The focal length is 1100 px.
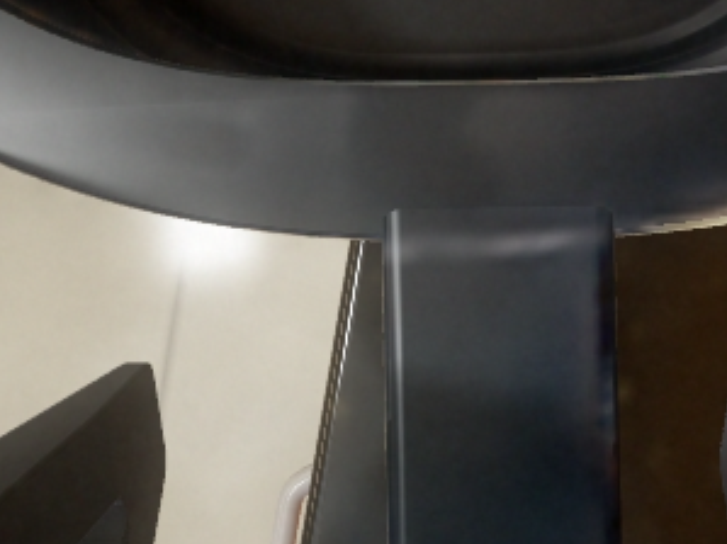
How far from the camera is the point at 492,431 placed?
0.412ft

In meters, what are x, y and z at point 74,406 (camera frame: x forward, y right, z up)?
(0.099, -0.025, -0.012)

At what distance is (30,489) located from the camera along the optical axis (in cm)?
8.3

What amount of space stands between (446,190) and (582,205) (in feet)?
0.052

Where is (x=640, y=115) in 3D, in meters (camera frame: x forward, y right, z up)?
(0.125, 0.032, 0.018)

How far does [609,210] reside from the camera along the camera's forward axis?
12.6 cm

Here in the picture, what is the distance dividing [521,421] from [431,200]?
0.089 ft

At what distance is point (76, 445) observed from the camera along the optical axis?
92 mm

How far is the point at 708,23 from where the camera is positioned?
0.212 m

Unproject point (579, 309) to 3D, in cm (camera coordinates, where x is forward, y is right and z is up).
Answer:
(12.5, 2.5, -0.4)

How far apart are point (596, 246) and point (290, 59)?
11.0 centimetres

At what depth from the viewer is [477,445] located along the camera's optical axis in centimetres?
12.6

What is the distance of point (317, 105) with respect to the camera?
0.127m

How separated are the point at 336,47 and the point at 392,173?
9.9 centimetres

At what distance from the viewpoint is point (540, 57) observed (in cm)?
21.6

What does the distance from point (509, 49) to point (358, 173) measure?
3.95 inches

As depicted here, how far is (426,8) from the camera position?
0.717ft

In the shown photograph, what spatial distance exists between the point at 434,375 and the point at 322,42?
0.112 m
